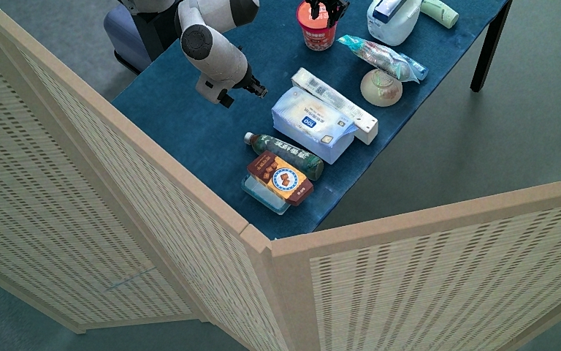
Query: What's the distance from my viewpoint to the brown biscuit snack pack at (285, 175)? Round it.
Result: 1.6 metres
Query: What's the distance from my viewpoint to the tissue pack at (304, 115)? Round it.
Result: 1.7 metres
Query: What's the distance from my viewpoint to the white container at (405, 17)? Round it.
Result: 1.8 metres
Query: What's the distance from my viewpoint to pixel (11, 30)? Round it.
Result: 0.8 metres
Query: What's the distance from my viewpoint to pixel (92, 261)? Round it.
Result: 1.7 metres
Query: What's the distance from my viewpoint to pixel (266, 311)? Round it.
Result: 1.2 metres
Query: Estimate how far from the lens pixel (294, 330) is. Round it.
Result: 1.0 metres
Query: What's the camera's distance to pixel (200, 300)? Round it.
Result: 2.1 metres
